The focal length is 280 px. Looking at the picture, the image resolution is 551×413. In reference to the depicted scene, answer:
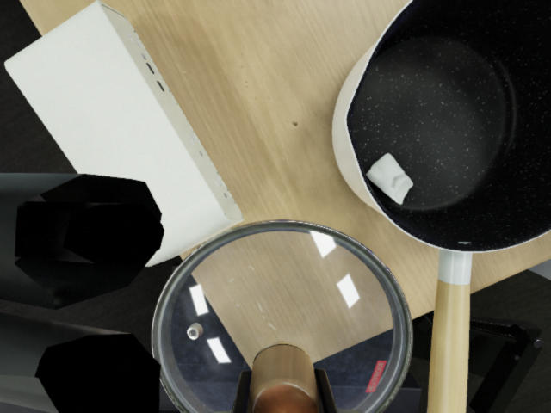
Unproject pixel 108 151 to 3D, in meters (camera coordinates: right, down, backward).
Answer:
(-0.114, -0.037, -0.189)

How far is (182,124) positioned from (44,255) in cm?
22.0

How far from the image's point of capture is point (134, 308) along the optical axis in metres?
1.090

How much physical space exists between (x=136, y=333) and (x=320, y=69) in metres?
1.237

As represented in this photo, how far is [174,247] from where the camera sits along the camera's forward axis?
0.205 m

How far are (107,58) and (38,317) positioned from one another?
1354mm

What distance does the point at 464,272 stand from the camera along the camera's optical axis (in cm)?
18.6

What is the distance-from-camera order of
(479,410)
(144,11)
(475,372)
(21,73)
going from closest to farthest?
(21,73), (144,11), (479,410), (475,372)

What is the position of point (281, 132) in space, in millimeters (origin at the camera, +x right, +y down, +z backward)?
(6, -64, -241)

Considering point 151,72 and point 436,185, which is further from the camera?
point 436,185

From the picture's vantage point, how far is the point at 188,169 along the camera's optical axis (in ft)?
0.630

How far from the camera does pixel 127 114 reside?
0.605 ft

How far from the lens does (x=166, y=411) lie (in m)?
0.310

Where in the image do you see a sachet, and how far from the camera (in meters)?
(395, 187), 0.236 meters

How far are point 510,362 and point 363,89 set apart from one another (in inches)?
15.89

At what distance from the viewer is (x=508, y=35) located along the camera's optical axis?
20.3cm

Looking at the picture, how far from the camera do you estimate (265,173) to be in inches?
9.80

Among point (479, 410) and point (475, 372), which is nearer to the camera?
point (479, 410)
